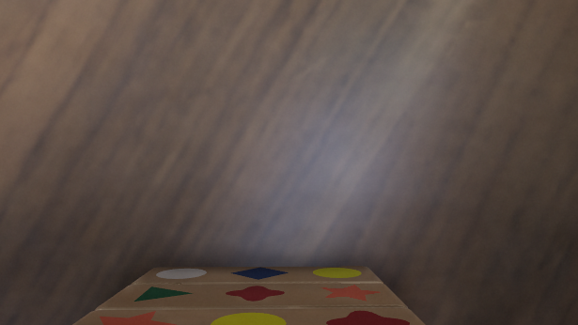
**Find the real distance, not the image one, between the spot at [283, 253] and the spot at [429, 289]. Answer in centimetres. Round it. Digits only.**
4

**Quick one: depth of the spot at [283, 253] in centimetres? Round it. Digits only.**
11

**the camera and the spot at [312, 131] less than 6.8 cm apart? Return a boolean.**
false

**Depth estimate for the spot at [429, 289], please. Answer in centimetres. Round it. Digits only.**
12

